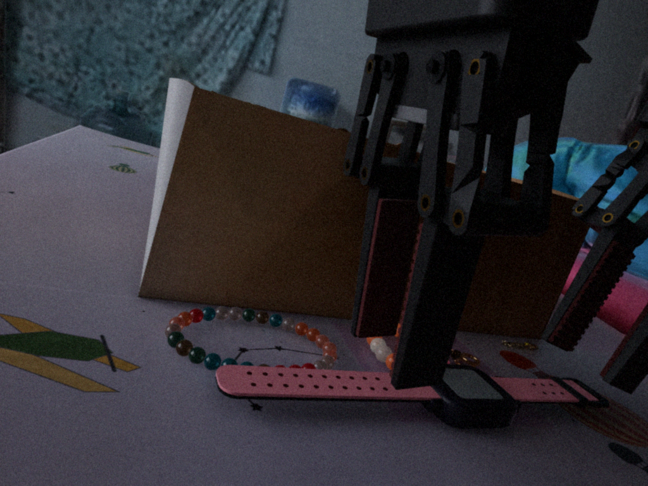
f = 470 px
1. How far off is point (443, 324) from the multicolour bead bracelet at (180, 343)? [centimetres]
11.7
2. Is the multicolour bead bracelet at (180, 343) or point (479, 378) the nearer one?
multicolour bead bracelet at (180, 343)
3. what's the real distance point (557, 400) to point (479, 378)
[centimetres]
4.7
4. Point (557, 400) is how far from the camera? [centimetres]
25.6
